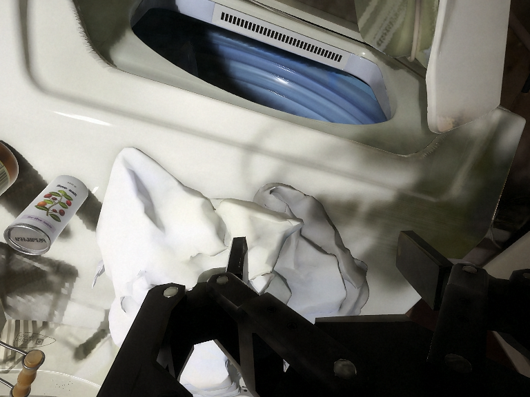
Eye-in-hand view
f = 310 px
The approach-axis offset between the TCP and the small white can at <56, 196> is 166 mm.
Reaching pixel <41, 123> means the fingers travel 260 mm to the left, 53 mm up and 179 mm forward.
The horizontal offset in the image from the tool tip to the small white can is 253 mm to the left.
The camera's distance to pixel <456, 14> comes out to 297 mm.
